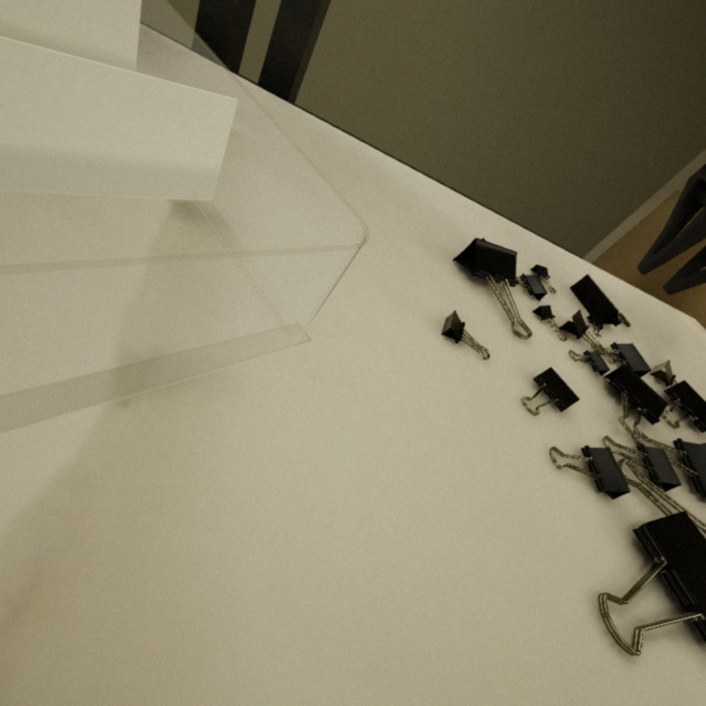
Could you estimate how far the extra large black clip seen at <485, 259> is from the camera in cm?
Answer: 28.4
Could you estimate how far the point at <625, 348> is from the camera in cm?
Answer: 33.7
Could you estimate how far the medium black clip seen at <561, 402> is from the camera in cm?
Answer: 22.4
